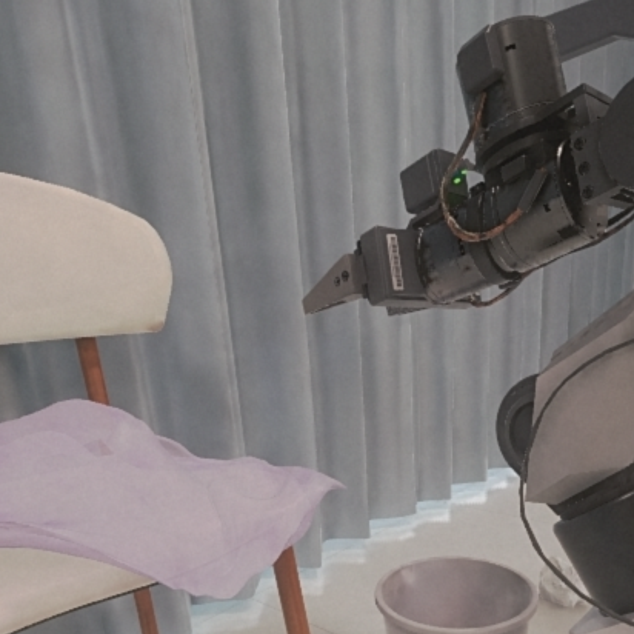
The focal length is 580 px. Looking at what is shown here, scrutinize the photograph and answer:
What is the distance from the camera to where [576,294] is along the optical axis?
2.448 m

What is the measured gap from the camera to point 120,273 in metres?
0.855

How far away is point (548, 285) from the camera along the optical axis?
2.280 m

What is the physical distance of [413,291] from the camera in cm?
41.8

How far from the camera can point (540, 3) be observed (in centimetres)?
213.0

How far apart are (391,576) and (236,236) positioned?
0.784 metres

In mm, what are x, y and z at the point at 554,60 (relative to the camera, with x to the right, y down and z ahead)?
(139, -134, 380)

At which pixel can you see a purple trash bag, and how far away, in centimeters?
[190, 513], 50.9 centimeters

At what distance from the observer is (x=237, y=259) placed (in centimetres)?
130.9

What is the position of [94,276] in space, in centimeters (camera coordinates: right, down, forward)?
(-29.3, -3.4, 85.4)

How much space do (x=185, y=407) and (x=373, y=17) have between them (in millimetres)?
1002

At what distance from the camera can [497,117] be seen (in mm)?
375

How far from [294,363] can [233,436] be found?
0.220 meters

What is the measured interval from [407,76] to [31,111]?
0.963 metres

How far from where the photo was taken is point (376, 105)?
157.2 cm
